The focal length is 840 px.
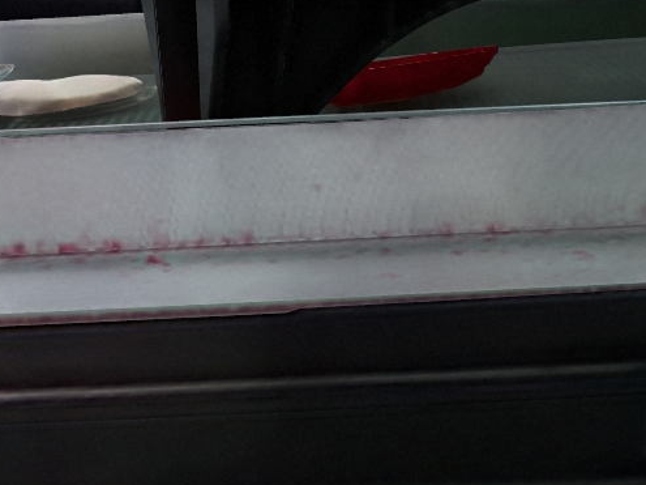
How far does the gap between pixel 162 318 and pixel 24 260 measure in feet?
0.184

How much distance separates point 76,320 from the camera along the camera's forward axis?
219 mm

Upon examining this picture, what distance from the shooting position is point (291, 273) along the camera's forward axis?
0.232 metres

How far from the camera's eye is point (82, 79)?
1.509 feet

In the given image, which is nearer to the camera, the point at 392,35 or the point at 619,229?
the point at 619,229

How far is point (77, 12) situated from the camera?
2.041 feet

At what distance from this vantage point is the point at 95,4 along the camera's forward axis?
0.622 m

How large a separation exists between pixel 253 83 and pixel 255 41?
1.4 cm

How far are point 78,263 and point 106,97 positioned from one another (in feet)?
0.743

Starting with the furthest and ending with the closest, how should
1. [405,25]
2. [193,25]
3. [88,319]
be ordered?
[193,25] > [405,25] > [88,319]

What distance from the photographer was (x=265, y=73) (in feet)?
0.903

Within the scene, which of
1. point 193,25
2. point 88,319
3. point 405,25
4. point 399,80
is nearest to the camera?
point 88,319

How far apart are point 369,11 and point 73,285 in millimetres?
134

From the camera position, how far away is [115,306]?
0.219 m

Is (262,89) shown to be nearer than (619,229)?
No

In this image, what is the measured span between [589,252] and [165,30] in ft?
0.558

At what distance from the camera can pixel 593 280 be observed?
0.729 feet

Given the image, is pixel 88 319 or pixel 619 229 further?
pixel 619 229

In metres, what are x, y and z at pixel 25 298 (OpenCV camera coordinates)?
(-0.080, 0.015, 0.225)

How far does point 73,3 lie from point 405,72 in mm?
322

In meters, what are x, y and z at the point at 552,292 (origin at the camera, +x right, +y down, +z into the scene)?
(0.059, 0.013, 0.220)

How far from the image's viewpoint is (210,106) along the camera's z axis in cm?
26.5

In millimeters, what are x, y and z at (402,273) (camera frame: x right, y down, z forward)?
(22, 9, 230)
